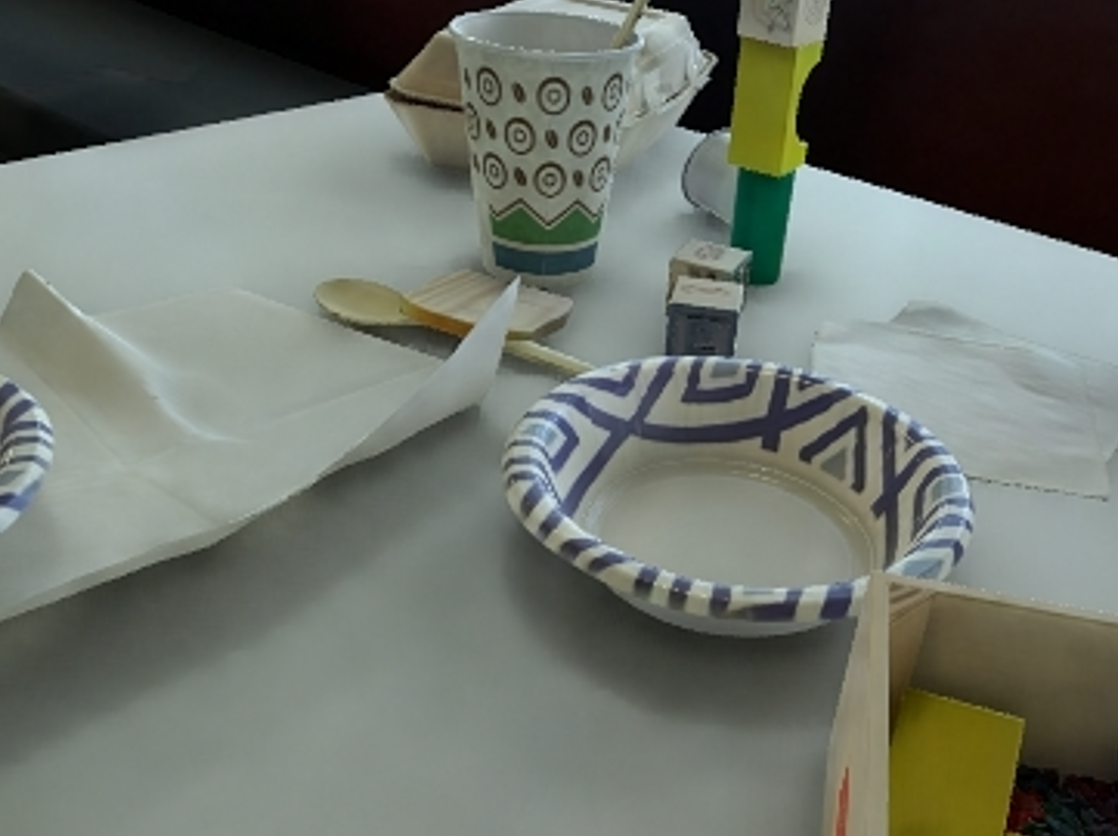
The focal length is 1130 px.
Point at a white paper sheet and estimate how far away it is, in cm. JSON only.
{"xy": [131, 382], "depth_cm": 42.1}
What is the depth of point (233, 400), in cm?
43.3
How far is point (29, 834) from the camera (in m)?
0.263
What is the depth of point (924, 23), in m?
1.219
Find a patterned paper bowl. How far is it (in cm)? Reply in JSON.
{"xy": [729, 496], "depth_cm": 40.9}
